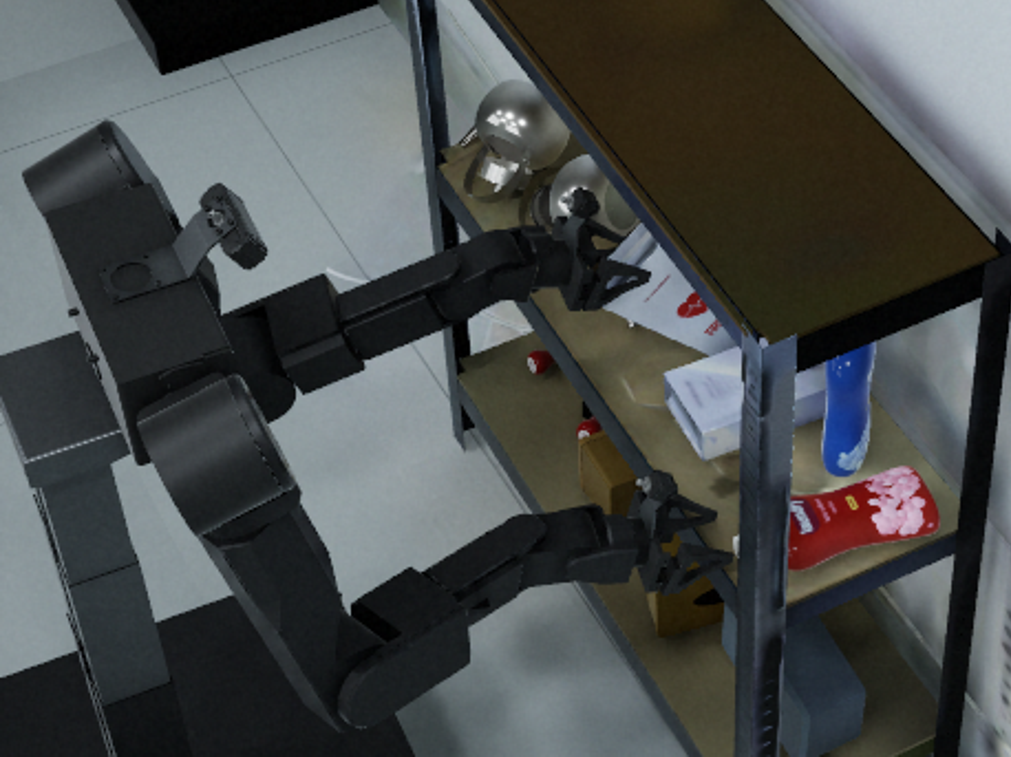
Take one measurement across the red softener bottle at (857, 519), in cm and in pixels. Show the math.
True size: about 7.4 cm
Edge pixels: (848, 485), (865, 544)
Size in pixels = sqrt((865 - 848)^2 + (544 - 485)^2) = 61 px
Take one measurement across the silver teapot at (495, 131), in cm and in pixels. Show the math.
True size: about 10.5 cm
Edge pixels: (479, 109), (525, 171)
Size in pixels = sqrt((525 - 479)^2 + (171 - 109)^2) = 77 px
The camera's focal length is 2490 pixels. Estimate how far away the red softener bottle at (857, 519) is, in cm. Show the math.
Depth = focal length * true size / size in pixels = 2490 * 7.4 / 61 = 302.1 cm
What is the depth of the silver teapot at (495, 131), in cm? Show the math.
Depth = focal length * true size / size in pixels = 2490 * 10.5 / 77 = 339.5 cm
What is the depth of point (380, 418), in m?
3.786
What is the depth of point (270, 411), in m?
2.876
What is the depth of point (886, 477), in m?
2.883
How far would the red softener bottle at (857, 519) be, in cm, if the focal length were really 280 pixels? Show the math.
Depth = focal length * true size / size in pixels = 280 * 7.4 / 61 = 34.0 cm
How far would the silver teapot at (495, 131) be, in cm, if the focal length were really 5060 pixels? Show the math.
Depth = focal length * true size / size in pixels = 5060 * 10.5 / 77 = 690.0 cm
